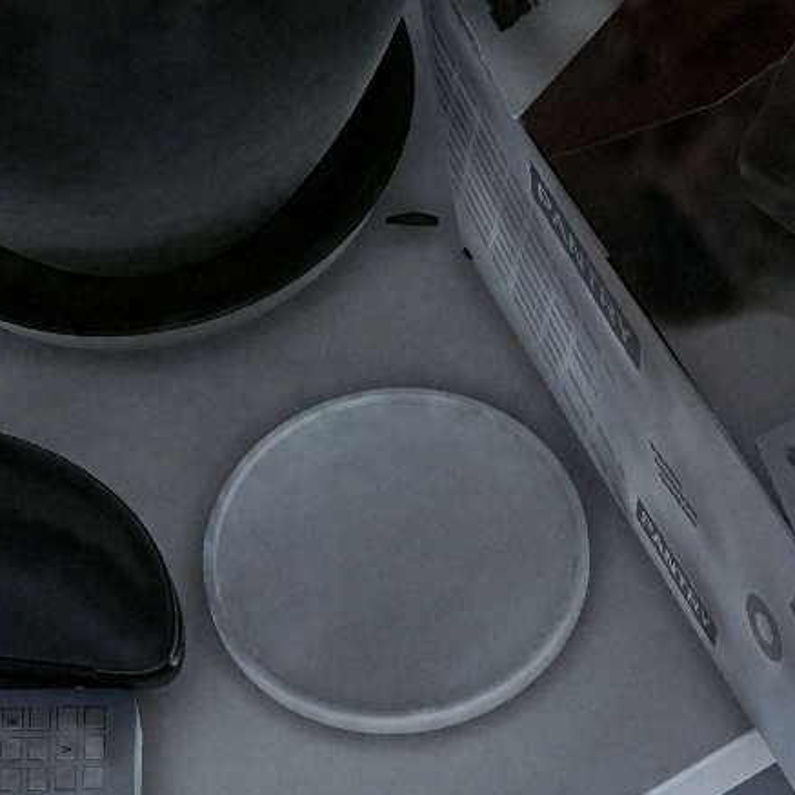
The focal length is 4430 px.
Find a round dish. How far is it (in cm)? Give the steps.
Position in the image: (379, 599)
Opposite edges: (204, 560), (589, 560)
Size in pixels = 589 - 204 = 385 px
Actual size ≈ 11.5 cm
Distance = focal length * actual size / size in pixels = 4430 * 11.5 / 385 = 132.3 cm
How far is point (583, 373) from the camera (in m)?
1.289
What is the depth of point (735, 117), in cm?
128.4
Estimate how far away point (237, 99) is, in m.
1.232
